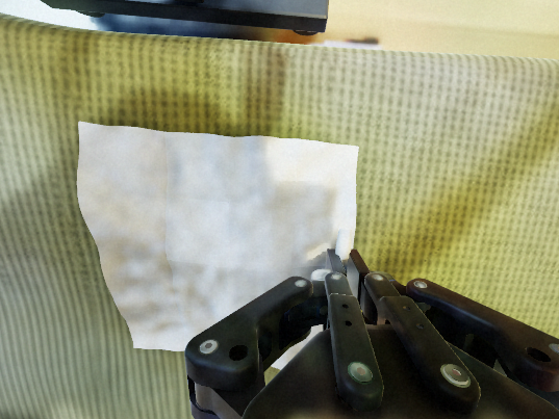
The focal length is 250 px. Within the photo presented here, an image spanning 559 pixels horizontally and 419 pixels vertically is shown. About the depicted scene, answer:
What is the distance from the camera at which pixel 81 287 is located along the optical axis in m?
0.19

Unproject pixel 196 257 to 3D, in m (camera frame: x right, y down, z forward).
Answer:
(-0.051, 0.031, 0.166)

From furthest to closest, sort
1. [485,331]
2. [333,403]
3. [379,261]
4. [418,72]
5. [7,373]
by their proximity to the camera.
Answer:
[7,373], [379,261], [418,72], [485,331], [333,403]

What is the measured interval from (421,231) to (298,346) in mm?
117

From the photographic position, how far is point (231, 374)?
7.1cm

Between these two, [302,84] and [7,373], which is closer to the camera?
[302,84]

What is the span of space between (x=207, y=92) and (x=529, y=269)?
26.0 cm

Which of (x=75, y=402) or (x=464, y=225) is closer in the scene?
(x=464, y=225)

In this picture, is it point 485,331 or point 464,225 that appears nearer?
point 485,331

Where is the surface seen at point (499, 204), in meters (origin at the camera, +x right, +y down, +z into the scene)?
(0.157, -0.004, 0.155)

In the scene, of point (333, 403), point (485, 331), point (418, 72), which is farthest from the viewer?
point (418, 72)

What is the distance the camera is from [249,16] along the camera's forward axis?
1.680ft

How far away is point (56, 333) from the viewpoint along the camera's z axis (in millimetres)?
203

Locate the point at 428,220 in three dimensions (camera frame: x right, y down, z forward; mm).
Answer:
(107, 8, 160)

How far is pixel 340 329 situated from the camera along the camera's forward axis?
0.249 feet

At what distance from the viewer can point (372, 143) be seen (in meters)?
0.15

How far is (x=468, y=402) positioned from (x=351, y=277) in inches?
3.54

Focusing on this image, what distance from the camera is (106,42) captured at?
0.509 feet

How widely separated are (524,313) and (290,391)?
0.733ft

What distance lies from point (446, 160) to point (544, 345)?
0.12 metres

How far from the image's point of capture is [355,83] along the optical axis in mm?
147

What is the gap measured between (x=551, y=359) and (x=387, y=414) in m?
0.06

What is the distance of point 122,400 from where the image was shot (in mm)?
215
